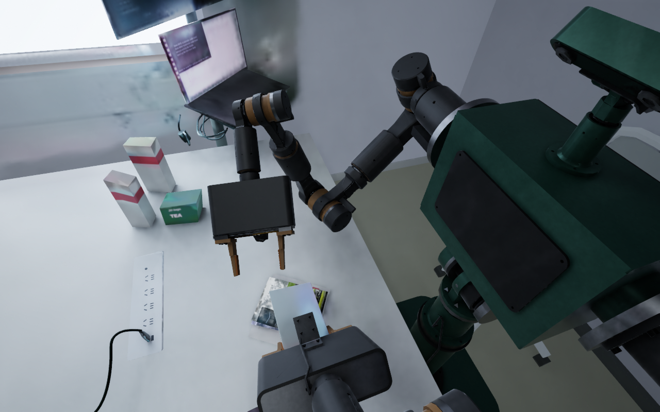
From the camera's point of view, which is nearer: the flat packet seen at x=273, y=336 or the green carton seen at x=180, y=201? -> the flat packet
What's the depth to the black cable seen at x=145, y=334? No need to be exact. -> 72 cm
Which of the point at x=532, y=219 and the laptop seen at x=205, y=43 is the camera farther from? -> the laptop seen at x=205, y=43
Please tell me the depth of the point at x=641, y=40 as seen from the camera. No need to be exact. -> 31 cm
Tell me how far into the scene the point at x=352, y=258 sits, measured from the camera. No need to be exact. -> 92 cm
